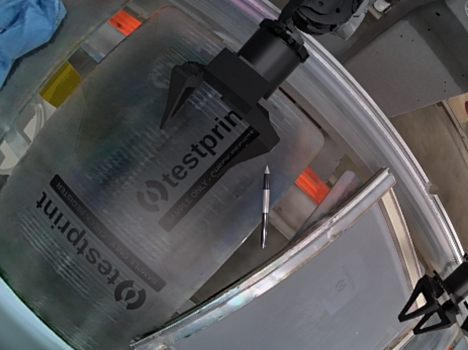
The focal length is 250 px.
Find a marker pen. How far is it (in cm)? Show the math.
Position in the image: (265, 223)
Opposite edges: (263, 247), (267, 165)
Size in the image = √((267 - 263)² + (247 - 165)²) = 82 px
Actual size ≈ 13.8 cm
Depth = focal length × actual size / size in the image = 250 × 13.8 / 82 = 42.1 cm
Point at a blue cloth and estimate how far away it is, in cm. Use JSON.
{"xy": [31, 8], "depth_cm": 34.9}
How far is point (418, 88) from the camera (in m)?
0.36
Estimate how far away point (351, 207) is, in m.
0.42
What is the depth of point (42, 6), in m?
0.35
